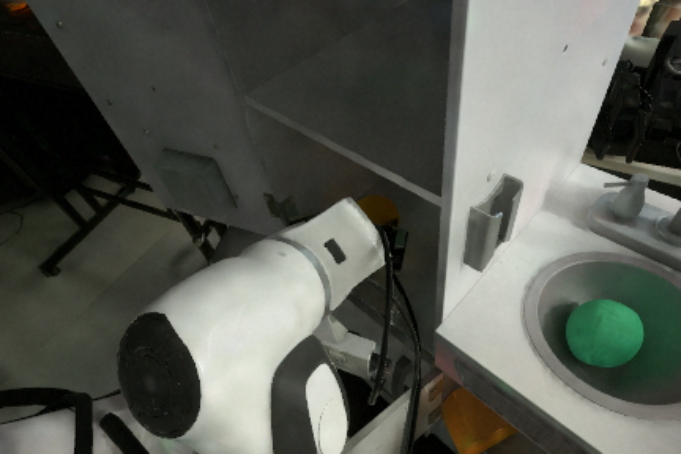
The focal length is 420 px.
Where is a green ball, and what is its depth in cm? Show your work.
Pixel: (598, 325)
Endpoints: (604, 299), (604, 367)
Size in the image = 367 - 299 = 68 px
Physical size ~ 6.3 cm
Distance = focal length * physical size / size in the image = 420 * 6.3 / 68 = 38.9 cm
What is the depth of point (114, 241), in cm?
172.2
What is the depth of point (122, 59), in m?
0.451
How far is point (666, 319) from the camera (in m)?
0.406
